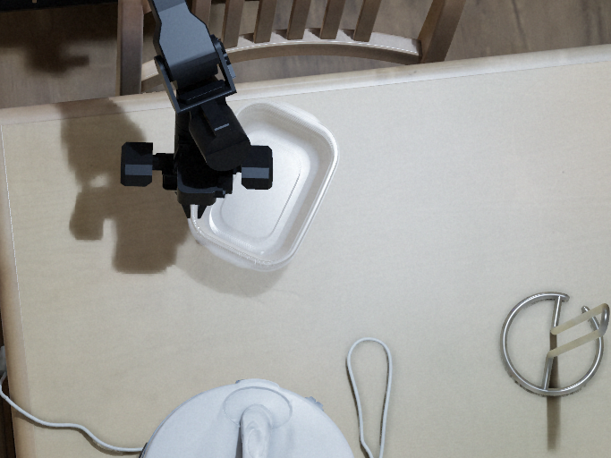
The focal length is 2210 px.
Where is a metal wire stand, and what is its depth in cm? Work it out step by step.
Location: (593, 319)
Endpoints: (501, 333), (602, 353)
Apparent size = √((602 − 501)² + (353 − 333)²) = 103 px
Real size ≈ 13.4 cm
Distance = focal length × real size / apparent size = 2210 × 13.4 / 103 = 287.5 cm
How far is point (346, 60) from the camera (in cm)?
371.8
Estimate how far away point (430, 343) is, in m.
2.860
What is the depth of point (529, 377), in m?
2.858
